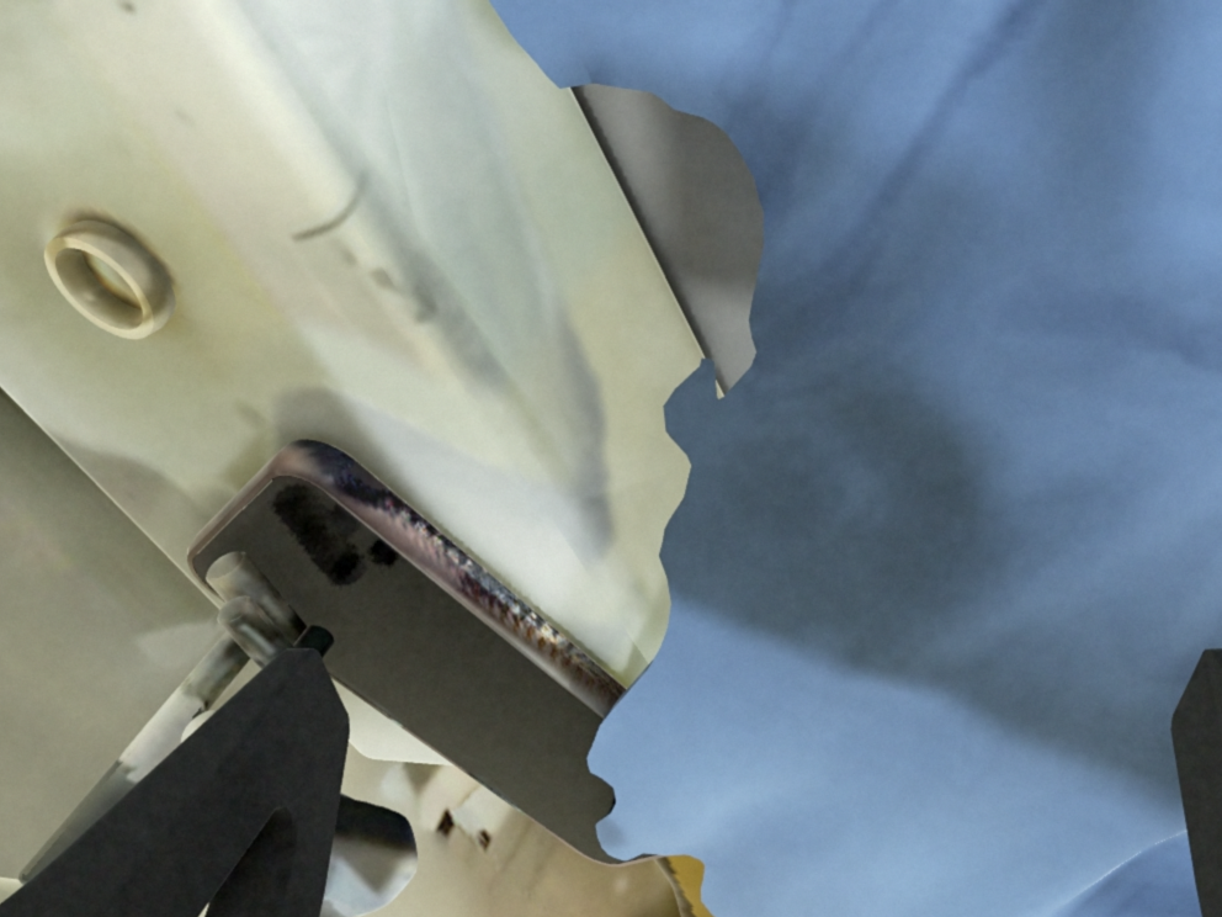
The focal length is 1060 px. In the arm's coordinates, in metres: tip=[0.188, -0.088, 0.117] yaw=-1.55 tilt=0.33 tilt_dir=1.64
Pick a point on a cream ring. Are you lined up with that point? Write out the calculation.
Cream ring: pixel (95, 303)
Going straight down, the gripper lands at: (871, 403)
Gap right in the image ≈ -0.168 m
Gap up in the image ≈ -0.035 m, after correcting for the viewing angle (in raw pixels, the point is above the landing spot)
Image right, in the arm's axes = (cos(yaw), sin(yaw)) = (cos(-1.55), sin(-1.55)) = (0.021, -1.000)
Image up, in the arm's axes = (-sin(yaw), cos(yaw)) = (1.000, 0.021)
Move = gap right · image right + gap up · image up = -0.168 · (0.021, -1.000) + (-0.035) · (1.000, 0.021) = (-0.039, 0.167) m
New position = tip + move = (0.188, -0.088) + (-0.039, 0.167) = (0.149, 0.079) m
Distance to move = √((-0.039)² + 0.167²) = 0.171 m
Lined up (within 0.02 m)? 0.171 ≥ 0.02, so no
